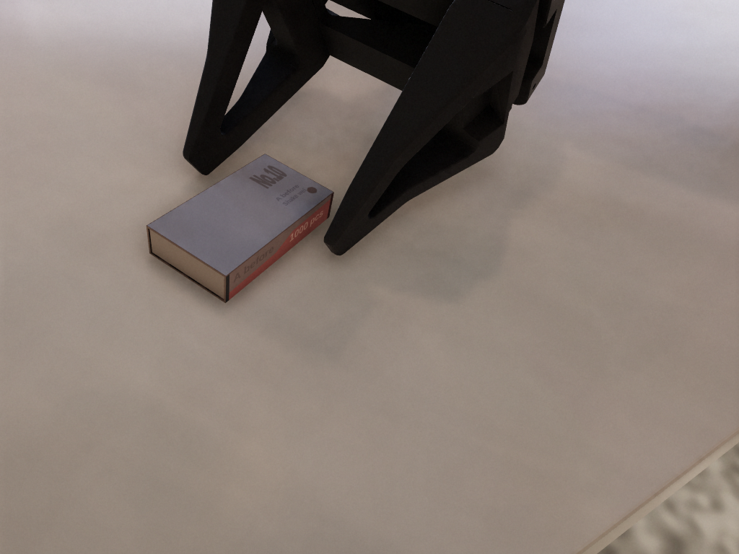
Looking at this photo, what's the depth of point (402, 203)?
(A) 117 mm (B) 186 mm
(B)

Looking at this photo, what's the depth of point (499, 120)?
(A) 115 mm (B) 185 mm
(B)

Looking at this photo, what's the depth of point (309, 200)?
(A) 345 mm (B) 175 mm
(B)

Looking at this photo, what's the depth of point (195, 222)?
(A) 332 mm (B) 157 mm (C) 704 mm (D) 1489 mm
(B)

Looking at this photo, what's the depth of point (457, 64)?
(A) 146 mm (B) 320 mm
(A)

